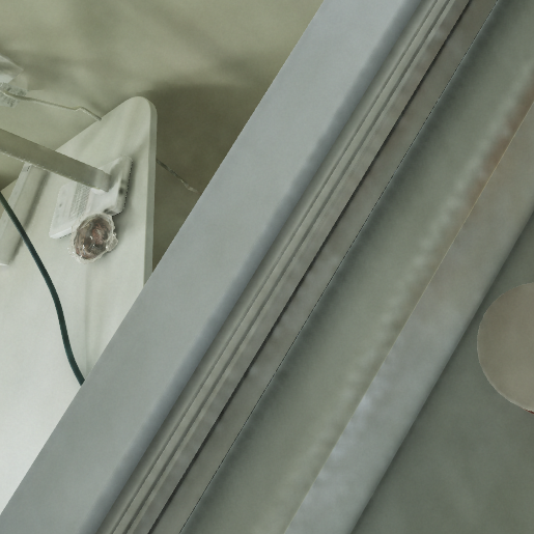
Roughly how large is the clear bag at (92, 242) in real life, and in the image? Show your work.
Real size ≈ 7.6 cm
Endpoints: (85, 212), (96, 260)
Size in pixels = √((96 − 85)² + (260 − 212)²) = 49 px
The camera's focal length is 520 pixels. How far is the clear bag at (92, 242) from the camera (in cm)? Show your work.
Distance = focal length × real size ÷ size in pixels = 520 × 7.6 ÷ 49 = 80.7 cm
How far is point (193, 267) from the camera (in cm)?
23.1
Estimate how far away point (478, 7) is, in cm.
24.0
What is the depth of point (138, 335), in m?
0.23
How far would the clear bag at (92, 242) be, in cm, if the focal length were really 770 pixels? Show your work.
Distance = focal length × real size ÷ size in pixels = 770 × 7.6 ÷ 49 = 119.4 cm
